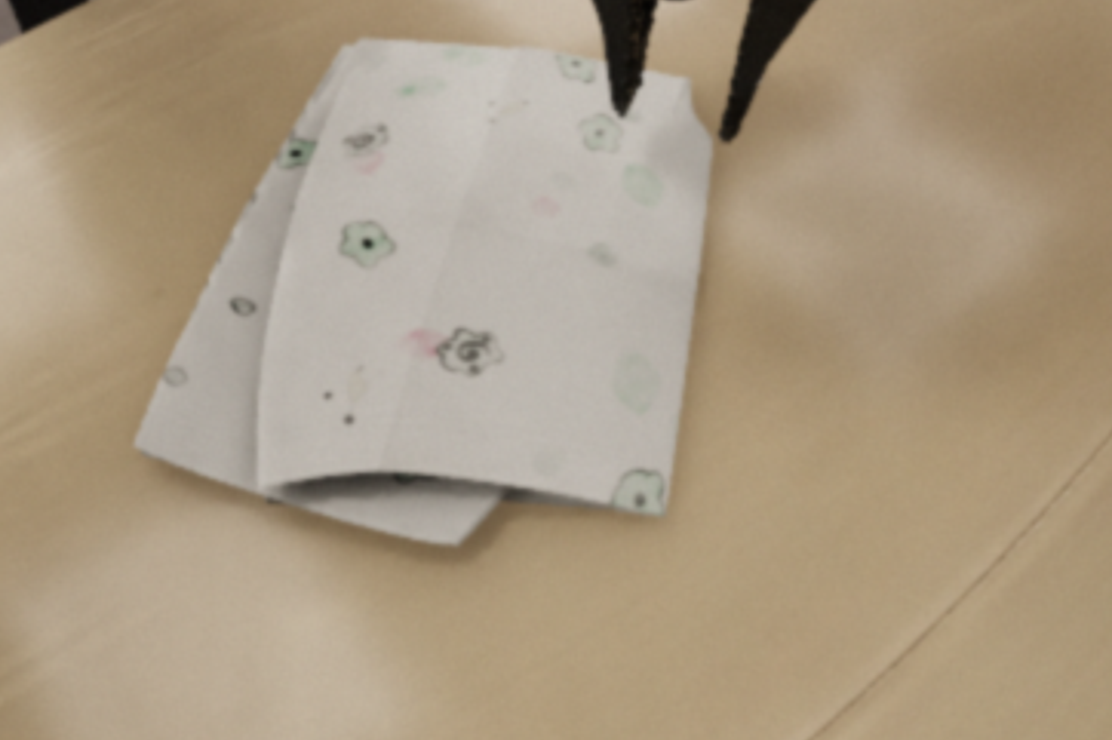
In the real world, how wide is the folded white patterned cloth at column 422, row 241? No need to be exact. It's about 6 inches across.
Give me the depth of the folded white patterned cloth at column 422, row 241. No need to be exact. Looks like 11 inches.
